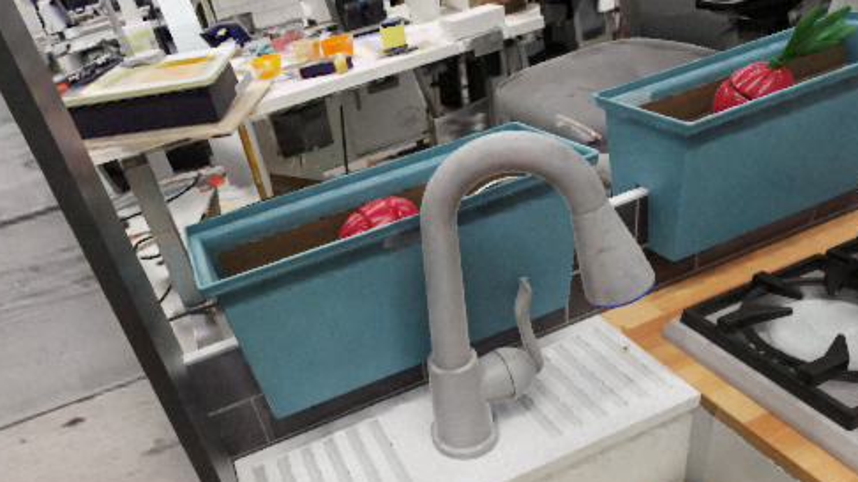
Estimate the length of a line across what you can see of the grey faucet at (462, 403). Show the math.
True span: about 4.7 cm
Edges: (430, 405), (499, 401)
Span in pixels = sqrt((499 - 430)^2 + (405 - 401)^2) = 69 px
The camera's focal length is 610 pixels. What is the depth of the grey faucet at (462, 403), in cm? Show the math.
Distance from the camera = focal length * true span / span in pixels = 610 * 4.7 / 69 = 41.6 cm
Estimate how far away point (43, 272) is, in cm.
31.9
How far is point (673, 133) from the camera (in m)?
0.422
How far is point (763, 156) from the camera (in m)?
0.450
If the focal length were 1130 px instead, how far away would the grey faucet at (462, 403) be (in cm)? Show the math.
Distance from the camera = focal length * true span / span in pixels = 1130 * 4.7 / 69 = 77.0 cm
